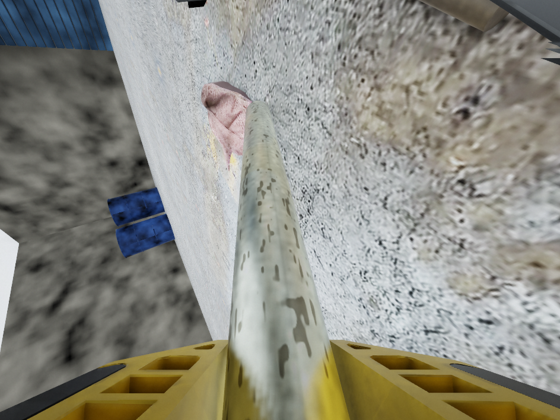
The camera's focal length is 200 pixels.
- sideways and up-down gripper shift to the pink cloth rag seen at (231,105): Left by 6.0 cm, then up by 23.0 cm.
- TCP to the pink cloth rag seen at (231,105) along tool axis: 24.5 cm.
